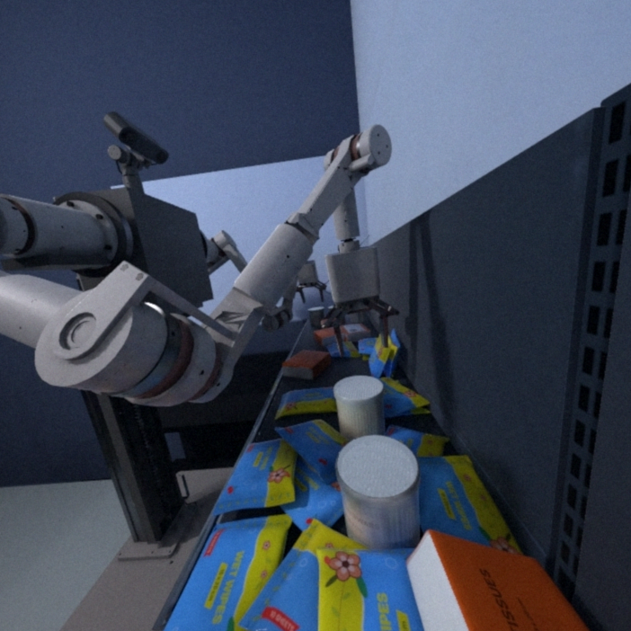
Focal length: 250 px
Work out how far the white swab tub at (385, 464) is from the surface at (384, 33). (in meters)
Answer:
approximately 1.016 m
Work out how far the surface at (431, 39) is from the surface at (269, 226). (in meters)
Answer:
approximately 1.005 m
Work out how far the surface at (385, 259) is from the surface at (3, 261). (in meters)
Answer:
approximately 0.744 m
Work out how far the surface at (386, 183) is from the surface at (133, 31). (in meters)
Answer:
approximately 1.460 m
